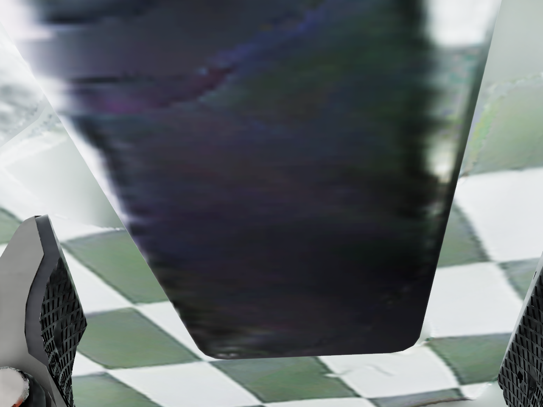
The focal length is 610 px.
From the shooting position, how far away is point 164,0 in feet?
0.336

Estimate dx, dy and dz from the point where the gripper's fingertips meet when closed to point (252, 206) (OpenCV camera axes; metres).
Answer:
(-0.010, 0.001, 0.005)

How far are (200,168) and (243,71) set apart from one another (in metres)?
0.026

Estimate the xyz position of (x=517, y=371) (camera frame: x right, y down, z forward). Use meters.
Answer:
(0.050, 0.034, 0.122)

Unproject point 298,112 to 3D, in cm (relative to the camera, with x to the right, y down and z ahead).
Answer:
(0.5, -1.8, 11.8)

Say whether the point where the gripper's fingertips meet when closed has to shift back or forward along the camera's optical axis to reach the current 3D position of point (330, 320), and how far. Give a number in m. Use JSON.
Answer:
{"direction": "forward", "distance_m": 0.036}

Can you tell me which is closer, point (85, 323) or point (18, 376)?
point (18, 376)

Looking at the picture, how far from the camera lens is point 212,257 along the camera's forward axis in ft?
0.487

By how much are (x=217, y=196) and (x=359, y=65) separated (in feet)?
0.142

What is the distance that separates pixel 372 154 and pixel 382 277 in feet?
0.134

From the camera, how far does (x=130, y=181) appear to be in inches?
5.15

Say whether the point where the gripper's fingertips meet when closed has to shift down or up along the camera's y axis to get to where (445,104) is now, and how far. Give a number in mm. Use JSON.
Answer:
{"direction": "up", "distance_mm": 19}

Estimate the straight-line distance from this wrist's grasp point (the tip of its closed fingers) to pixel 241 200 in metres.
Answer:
0.013

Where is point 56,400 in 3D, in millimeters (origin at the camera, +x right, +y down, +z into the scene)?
(-32, 29, 90)

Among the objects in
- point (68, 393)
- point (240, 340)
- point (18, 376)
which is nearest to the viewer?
point (18, 376)

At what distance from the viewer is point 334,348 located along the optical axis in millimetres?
176

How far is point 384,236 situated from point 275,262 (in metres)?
0.027

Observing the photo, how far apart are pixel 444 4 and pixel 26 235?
85mm

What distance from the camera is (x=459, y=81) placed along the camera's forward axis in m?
0.114

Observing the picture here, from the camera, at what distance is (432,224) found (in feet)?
0.461

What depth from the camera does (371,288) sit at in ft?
0.516

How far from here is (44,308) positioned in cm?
10.3

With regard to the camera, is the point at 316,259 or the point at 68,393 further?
the point at 316,259

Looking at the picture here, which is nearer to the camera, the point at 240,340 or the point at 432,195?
the point at 432,195

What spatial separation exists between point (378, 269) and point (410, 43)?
0.206 ft

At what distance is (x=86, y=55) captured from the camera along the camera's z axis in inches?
4.31

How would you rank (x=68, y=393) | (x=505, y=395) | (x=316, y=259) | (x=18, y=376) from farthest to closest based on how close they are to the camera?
(x=316, y=259), (x=505, y=395), (x=68, y=393), (x=18, y=376)
